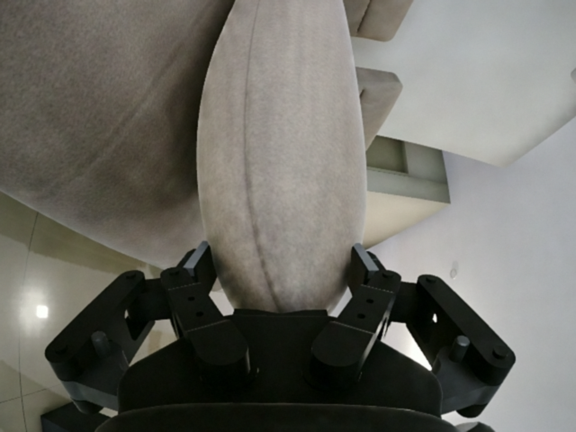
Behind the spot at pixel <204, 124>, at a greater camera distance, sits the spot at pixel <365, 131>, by 1091 mm.
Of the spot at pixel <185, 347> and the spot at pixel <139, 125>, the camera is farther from the spot at pixel <139, 125>.
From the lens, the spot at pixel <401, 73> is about 1368 mm away.
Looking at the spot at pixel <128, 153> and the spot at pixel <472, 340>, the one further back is the spot at pixel <128, 153>.
